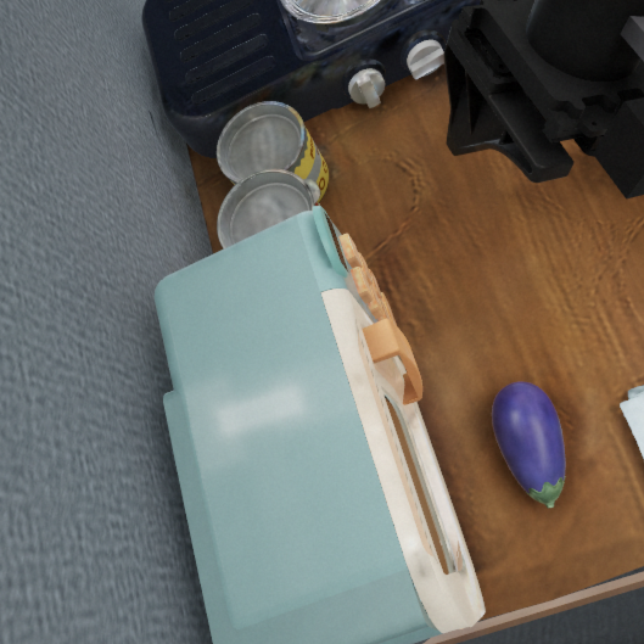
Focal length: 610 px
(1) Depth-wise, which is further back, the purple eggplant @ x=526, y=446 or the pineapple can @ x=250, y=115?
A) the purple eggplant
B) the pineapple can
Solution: B
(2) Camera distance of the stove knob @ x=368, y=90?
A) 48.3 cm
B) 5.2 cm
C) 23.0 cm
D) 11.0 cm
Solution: A
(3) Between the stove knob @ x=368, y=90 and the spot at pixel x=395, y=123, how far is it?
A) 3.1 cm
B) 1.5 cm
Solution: A
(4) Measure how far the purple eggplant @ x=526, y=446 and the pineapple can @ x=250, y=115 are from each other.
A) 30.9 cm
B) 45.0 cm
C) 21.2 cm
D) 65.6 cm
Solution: A
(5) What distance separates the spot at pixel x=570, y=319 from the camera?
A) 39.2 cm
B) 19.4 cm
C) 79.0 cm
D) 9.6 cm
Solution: A
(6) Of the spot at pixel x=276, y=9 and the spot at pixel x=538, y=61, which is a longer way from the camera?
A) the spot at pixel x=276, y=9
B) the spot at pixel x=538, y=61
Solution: A
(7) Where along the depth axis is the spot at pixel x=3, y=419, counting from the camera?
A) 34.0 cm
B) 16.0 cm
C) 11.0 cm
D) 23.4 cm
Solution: D
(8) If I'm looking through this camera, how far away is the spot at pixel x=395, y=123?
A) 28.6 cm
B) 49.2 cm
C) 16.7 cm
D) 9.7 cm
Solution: B
